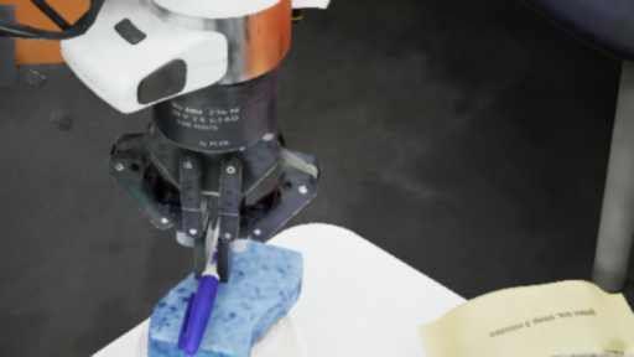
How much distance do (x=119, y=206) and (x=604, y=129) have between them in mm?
666

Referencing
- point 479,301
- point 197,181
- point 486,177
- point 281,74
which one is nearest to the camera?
point 197,181

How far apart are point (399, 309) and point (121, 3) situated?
0.393 metres

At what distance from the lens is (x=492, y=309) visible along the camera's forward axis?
1286 millimetres

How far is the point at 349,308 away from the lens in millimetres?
1365

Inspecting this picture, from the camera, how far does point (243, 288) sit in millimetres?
1213

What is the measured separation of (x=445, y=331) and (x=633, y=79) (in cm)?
97.0

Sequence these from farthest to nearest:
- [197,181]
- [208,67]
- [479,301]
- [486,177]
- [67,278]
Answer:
[486,177]
[67,278]
[479,301]
[197,181]
[208,67]

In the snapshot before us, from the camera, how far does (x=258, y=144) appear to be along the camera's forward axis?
44.47 inches

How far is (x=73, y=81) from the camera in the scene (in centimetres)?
262.2

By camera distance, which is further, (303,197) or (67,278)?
(67,278)

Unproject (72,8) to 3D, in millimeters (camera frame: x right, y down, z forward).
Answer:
(-355, -247, 2758)

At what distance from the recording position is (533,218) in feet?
7.945

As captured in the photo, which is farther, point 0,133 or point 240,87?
point 0,133

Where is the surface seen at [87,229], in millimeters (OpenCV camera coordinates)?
(-288, 64, 2381)

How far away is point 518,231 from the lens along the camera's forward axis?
2.402m

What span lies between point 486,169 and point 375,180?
5.84 inches

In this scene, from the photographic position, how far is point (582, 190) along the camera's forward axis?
2469 millimetres

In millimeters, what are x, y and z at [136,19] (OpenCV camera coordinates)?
(-100, -88, 1055)

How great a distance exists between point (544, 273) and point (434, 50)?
1.582 feet

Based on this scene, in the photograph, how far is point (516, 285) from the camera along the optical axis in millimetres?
2323

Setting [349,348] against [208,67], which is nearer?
[208,67]

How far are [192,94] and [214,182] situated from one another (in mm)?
89
